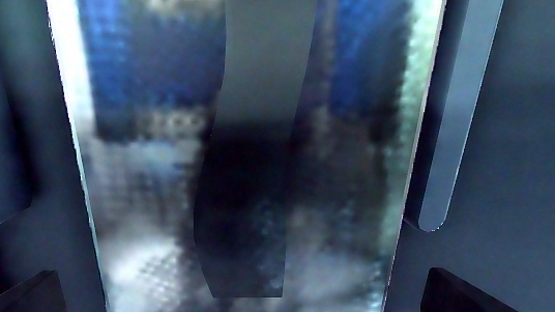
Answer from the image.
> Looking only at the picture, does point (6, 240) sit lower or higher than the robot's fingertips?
Point (6, 240) is higher in the picture.
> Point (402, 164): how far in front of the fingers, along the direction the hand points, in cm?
Along the gripper's pointing direction, point (402, 164) lies ahead of the fingertips by 0.5 centimetres.
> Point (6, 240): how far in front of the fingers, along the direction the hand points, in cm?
Along the gripper's pointing direction, point (6, 240) lies ahead of the fingertips by 1.8 centimetres.
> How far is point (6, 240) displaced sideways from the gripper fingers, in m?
The off-center distance of point (6, 240) from the gripper centerline is 0.065 metres left.
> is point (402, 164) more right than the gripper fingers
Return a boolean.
True
